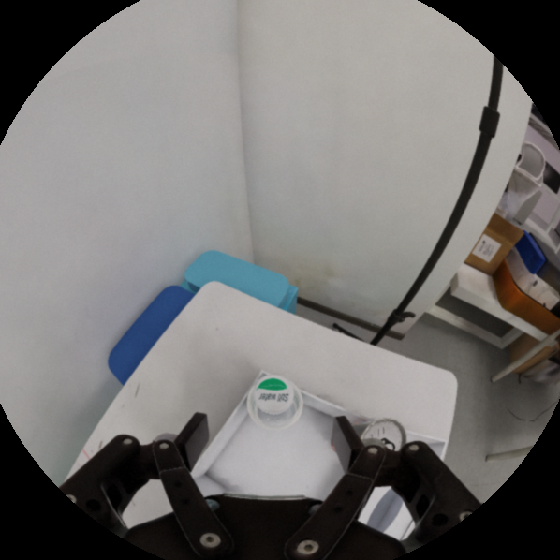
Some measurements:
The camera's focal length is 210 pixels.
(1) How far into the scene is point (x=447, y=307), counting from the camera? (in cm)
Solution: 101.7 centimeters
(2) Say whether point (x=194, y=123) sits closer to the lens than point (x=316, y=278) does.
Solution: Yep
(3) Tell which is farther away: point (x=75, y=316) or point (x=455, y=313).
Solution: Point (x=455, y=313)
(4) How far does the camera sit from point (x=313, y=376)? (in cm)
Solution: 33.0 centimeters
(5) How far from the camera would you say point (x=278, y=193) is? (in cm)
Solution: 66.7 centimeters
